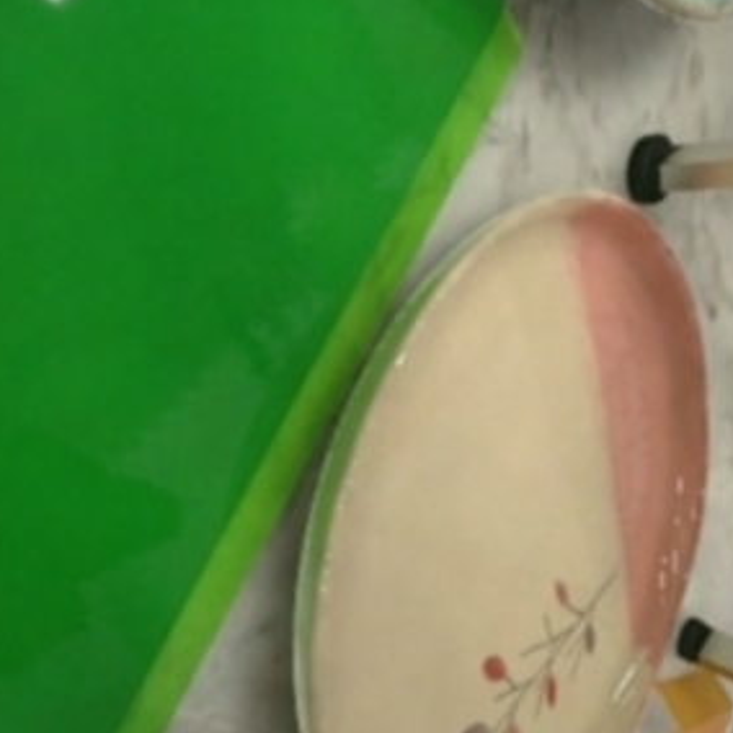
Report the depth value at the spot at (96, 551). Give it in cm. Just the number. 9.8
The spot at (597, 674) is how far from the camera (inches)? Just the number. 9.4
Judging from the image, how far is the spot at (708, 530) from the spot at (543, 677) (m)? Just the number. 0.188
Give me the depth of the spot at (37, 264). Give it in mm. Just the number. 82
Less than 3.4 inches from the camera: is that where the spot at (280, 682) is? No
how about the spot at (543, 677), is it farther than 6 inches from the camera Yes
